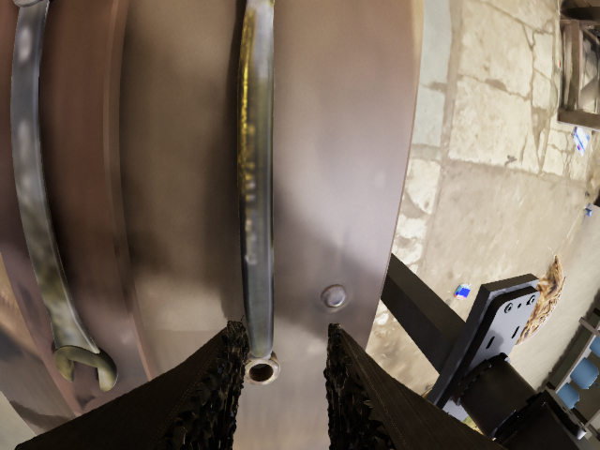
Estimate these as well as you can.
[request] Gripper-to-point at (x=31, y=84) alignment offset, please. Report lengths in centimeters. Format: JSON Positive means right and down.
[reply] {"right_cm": -9.4, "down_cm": -9.2}
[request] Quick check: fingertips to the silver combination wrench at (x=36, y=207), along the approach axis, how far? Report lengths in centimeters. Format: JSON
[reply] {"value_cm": 1.0}
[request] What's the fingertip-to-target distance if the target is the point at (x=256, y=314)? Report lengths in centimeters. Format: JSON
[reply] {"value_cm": 3.9}
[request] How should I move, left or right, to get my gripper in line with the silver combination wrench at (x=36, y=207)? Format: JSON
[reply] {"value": "left"}
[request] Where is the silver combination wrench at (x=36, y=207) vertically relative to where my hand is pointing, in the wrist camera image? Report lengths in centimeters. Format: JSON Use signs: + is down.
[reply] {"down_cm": -4.4}
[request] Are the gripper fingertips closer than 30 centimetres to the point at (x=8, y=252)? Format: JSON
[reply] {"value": true}
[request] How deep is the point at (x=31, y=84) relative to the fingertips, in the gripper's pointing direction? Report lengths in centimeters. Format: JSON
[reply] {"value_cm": 1.1}
